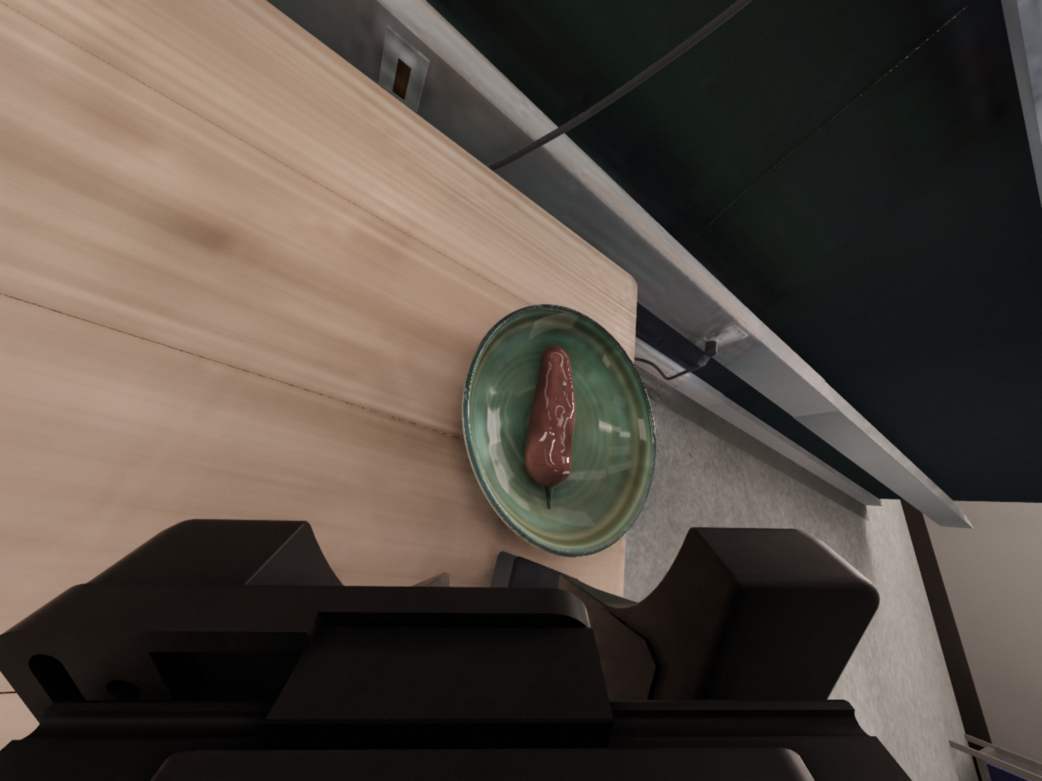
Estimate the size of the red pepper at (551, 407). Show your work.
Actual size ≈ 12.5 cm
Edges: (545, 491), (557, 346)
Size in pixels = √((557 - 545)² + (491 - 346)²) = 145 px
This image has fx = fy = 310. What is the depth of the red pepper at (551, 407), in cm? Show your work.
Distance from the camera = focal length × actual size / size in pixels = 310 × 12.5 / 145 = 26.7 cm
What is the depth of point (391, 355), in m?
0.240
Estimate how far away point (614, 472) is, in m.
0.295
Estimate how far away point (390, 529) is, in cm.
21.0
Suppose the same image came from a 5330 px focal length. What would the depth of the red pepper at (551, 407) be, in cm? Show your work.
Distance from the camera = focal length × actual size / size in pixels = 5330 × 12.5 / 145 = 459.5 cm
